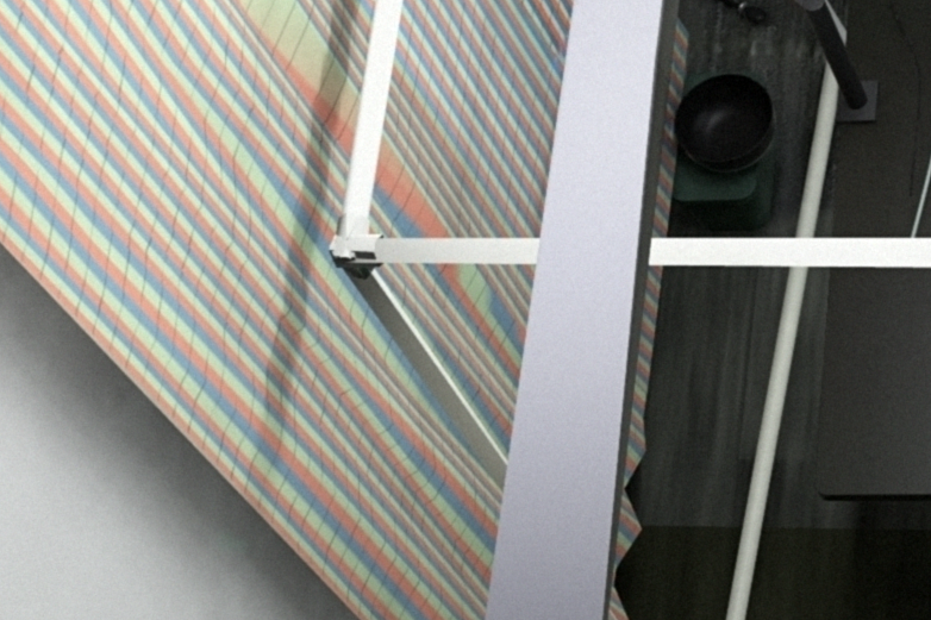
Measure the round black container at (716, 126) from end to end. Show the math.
Actual size: about 18.6 cm
Endpoints: (691, 158), (762, 86)
Apparent size = sqrt((762 - 691)^2 + (158 - 86)^2) = 101 px
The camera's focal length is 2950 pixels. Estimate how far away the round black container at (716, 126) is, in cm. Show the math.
Distance from the camera = focal length * actual size / apparent size = 2950 * 18.6 / 101 = 543.3 cm
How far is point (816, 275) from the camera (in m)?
5.28
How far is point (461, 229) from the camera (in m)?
4.35
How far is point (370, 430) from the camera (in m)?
4.02
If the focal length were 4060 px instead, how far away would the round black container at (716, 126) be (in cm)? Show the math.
Distance from the camera = focal length * actual size / apparent size = 4060 * 18.6 / 101 = 747.7 cm
